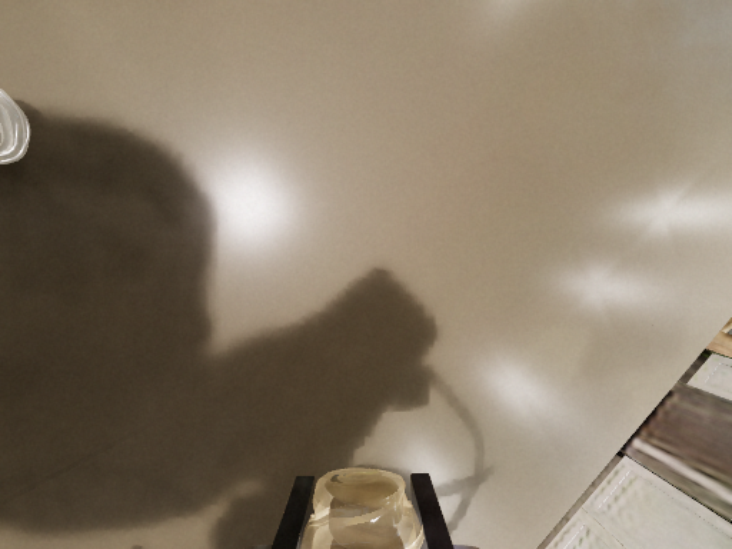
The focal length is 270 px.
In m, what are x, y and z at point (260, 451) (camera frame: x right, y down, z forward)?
(-0.073, 0.123, 0.185)

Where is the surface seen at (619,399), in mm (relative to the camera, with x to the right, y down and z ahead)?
(278, 137, 291)

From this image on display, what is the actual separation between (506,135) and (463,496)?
1.038ft

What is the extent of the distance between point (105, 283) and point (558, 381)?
0.365 metres

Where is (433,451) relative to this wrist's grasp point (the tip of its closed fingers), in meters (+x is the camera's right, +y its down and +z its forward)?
(0.059, 0.064, 0.124)

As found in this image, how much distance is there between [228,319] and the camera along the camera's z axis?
16.7 cm

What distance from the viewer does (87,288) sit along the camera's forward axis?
145mm

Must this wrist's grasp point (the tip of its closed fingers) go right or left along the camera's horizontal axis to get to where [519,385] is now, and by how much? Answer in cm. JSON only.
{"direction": "right", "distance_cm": 14.3}

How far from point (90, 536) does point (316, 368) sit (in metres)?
0.165

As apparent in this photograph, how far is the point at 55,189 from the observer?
0.135 m

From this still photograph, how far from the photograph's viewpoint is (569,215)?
235mm

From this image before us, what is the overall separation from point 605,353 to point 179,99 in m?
0.412

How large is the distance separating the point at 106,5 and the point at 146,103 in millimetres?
45

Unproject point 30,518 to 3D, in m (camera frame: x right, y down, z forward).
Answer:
(-0.192, 0.139, 0.152)

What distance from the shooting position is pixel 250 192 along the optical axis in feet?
0.528

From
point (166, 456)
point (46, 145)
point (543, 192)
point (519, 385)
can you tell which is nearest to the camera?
point (46, 145)

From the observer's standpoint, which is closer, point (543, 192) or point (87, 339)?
point (87, 339)

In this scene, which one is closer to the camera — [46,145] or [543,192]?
[46,145]

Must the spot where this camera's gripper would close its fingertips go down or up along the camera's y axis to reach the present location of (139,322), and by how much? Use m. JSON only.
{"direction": "up", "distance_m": 0.060}

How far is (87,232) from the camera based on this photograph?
141mm

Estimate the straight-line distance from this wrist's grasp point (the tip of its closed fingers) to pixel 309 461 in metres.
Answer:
0.113

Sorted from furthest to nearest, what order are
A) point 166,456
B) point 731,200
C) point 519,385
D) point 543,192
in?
point 731,200 > point 519,385 > point 543,192 > point 166,456

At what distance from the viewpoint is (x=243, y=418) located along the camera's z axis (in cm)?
17.8

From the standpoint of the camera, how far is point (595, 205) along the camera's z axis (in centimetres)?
24.2

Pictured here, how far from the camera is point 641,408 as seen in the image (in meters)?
0.305

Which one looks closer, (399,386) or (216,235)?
(216,235)

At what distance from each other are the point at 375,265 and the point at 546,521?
342 mm
